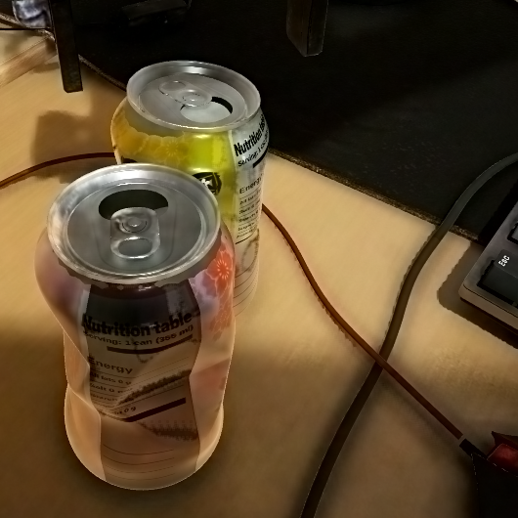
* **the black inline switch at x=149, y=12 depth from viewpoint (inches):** 21
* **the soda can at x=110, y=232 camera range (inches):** 8
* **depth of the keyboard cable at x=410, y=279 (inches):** 13
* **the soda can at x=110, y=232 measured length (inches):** 5
